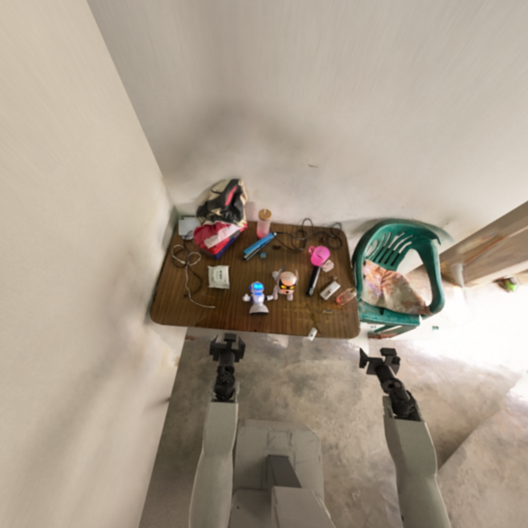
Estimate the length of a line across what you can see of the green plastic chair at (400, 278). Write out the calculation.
True size ≈ 75.1 cm
Edge pixels: (391, 218), (408, 331)
Apparent size = √((408 - 391)² + (331 - 218)²) = 114 px
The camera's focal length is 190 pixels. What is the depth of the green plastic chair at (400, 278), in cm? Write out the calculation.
Depth = focal length · true size / apparent size = 190 · 75.1 / 114 = 125.2 cm
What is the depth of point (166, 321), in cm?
97.1
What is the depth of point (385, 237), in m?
1.191
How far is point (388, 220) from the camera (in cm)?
113.3
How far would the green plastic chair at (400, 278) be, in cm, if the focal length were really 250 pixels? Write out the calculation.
Depth = focal length · true size / apparent size = 250 · 75.1 / 114 = 164.7 cm
